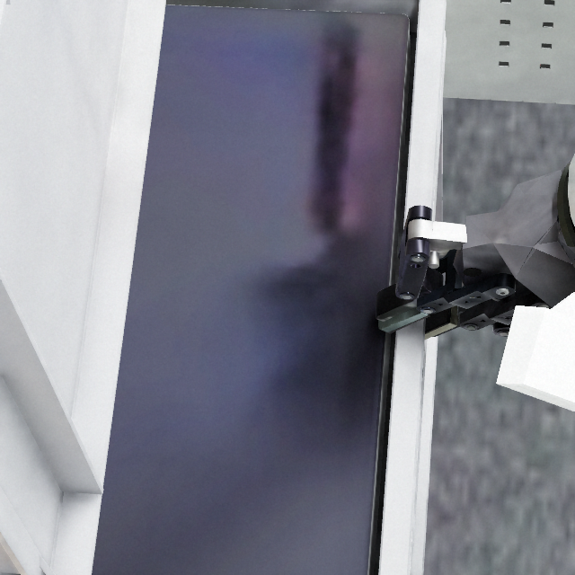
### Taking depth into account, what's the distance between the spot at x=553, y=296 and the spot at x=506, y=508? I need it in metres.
The distance is about 1.00 meters.

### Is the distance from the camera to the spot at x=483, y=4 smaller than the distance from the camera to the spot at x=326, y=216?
No.

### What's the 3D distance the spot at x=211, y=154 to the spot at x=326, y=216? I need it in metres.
0.07 meters

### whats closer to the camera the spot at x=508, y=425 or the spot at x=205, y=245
It looks like the spot at x=205, y=245 is nearer.

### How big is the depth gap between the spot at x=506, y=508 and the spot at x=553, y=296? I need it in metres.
The spot at x=506, y=508 sits 0.98 meters further back.

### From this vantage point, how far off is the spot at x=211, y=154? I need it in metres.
About 1.22 meters from the camera.

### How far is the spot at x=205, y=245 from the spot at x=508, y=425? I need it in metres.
Best guess: 0.91 meters.

